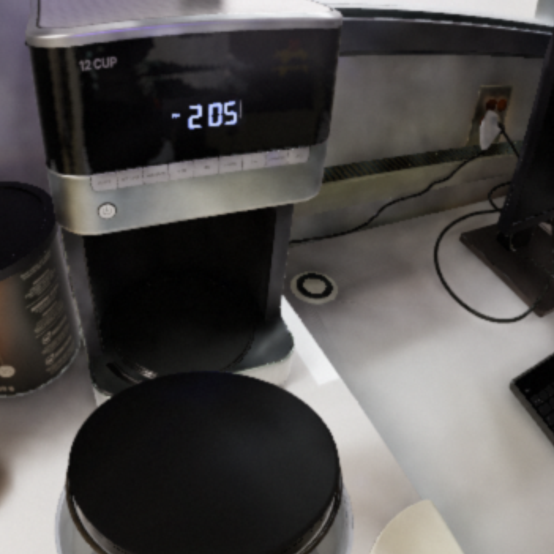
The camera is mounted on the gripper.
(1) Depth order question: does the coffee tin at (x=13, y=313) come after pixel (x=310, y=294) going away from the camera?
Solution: no
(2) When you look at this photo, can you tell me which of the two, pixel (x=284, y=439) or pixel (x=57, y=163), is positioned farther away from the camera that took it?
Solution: pixel (x=57, y=163)
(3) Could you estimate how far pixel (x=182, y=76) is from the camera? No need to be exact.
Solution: ~0.27 m
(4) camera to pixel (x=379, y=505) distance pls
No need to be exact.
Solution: ~0.42 m
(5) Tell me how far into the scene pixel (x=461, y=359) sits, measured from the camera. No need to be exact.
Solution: ~0.75 m
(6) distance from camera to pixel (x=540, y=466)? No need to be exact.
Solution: ~0.61 m
